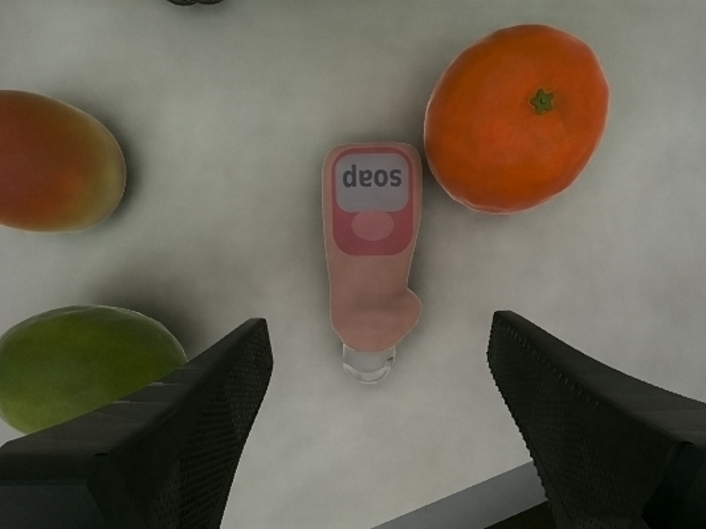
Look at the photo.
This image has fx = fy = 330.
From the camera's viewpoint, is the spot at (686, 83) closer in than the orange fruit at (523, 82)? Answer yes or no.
no
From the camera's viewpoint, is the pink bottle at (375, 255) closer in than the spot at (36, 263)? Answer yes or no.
yes
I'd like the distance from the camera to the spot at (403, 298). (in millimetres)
158 mm
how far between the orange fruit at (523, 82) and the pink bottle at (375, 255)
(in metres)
0.087 m
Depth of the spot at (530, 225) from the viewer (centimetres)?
17.8 cm
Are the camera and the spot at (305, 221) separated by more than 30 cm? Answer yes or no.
no
